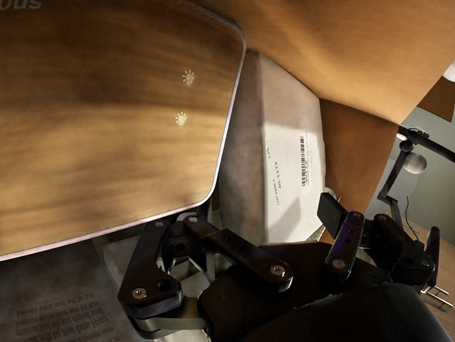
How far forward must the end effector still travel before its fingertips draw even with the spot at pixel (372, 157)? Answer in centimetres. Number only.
3.6

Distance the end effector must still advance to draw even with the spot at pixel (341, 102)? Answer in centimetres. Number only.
6.3

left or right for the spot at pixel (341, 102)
right

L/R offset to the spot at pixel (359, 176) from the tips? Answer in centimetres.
12.3 right

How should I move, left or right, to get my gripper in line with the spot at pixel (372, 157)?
right

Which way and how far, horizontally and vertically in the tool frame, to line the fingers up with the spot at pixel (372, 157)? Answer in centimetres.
13.4 right / 2.7 up

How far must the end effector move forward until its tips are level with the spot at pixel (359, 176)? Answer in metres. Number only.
0.041

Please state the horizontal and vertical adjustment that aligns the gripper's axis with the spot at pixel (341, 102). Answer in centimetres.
10.1 right / 8.5 up

